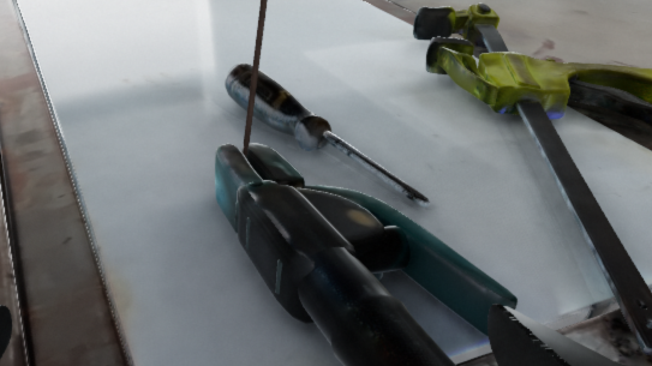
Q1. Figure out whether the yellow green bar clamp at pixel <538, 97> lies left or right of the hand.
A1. right

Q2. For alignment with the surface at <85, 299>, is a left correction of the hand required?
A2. Yes.

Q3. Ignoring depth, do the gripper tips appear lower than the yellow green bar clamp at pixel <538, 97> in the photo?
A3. Yes.

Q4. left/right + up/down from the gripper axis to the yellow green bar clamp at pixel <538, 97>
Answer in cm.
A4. right by 20.3 / down by 2.1

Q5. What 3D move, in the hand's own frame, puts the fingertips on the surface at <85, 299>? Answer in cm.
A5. left by 9.9 / down by 9.5 / forward by 18.7

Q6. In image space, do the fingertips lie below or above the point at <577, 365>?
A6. Above.

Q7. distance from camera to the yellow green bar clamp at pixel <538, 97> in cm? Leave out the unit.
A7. 49.0

